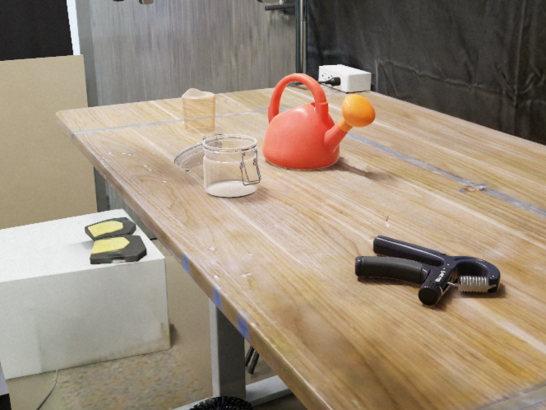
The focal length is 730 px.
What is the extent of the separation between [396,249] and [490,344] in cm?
18.9

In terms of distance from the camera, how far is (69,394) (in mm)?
2097

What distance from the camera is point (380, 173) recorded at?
45.63 inches

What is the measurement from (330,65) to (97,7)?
126.8cm

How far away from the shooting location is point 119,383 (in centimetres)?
214.6

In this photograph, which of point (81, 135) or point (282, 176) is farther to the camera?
point (81, 135)

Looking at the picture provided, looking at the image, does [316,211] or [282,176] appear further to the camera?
[282,176]

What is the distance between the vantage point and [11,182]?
2709 millimetres

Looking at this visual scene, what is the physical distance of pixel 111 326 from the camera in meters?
2.218

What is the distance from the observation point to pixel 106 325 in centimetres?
221.1

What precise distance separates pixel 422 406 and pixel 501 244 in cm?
35.5

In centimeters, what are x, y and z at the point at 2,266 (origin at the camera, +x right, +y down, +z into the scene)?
(-79.4, 17.9, 215.3)

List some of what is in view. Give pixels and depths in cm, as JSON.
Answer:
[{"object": "white power outlet box", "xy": [354, 81], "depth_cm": 173.2}, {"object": "red watering can", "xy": [307, 128], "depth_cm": 116.2}, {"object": "black hand grip exerciser", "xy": [414, 263], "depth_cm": 79.1}, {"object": "white rectangular block", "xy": [76, 275], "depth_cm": 212.8}, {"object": "clear cup", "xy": [197, 100], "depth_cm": 136.7}, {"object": "clear jar", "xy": [227, 151], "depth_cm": 103.0}]

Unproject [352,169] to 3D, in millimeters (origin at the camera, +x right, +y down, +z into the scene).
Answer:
(129, -58, 1181)

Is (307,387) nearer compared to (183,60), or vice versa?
(307,387)

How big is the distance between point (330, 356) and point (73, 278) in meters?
1.598

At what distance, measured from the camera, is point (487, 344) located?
0.679 m

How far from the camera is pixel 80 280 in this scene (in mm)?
2137
